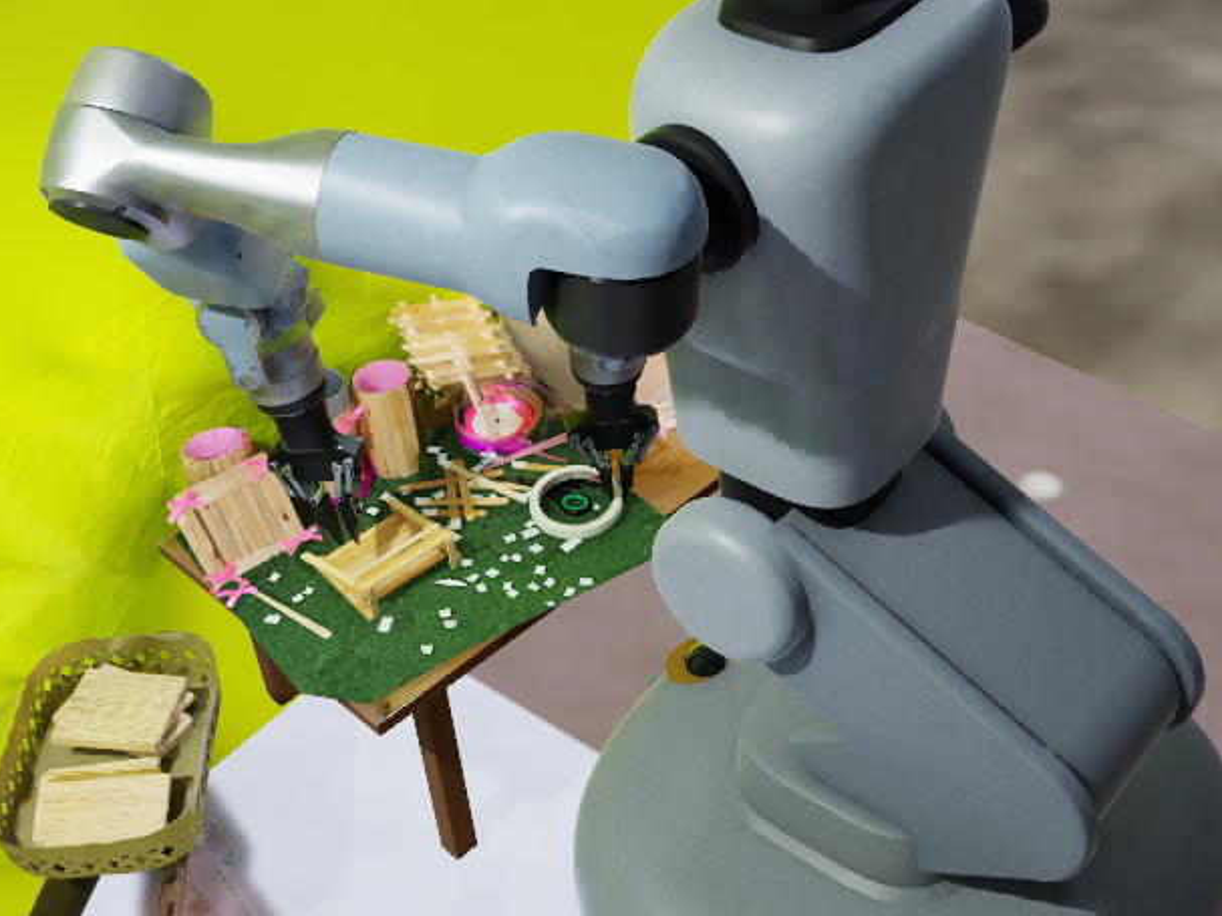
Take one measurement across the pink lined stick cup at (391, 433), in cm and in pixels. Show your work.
Physical size ≈ 12.8 cm
Edges: (377, 360), (400, 476)
Size in the image = sqrt((400 - 377)^2 + (476 - 360)^2) = 118 px
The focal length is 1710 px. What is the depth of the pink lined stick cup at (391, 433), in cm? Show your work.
Distance = focal length * physical size / size in the image = 1710 * 12.8 / 118 = 185.5 cm
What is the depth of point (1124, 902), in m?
1.442
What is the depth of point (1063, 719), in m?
1.304
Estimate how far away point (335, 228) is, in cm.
107.5
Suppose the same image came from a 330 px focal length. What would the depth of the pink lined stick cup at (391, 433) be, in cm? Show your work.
Distance = focal length * physical size / size in the image = 330 * 12.8 / 118 = 35.8 cm
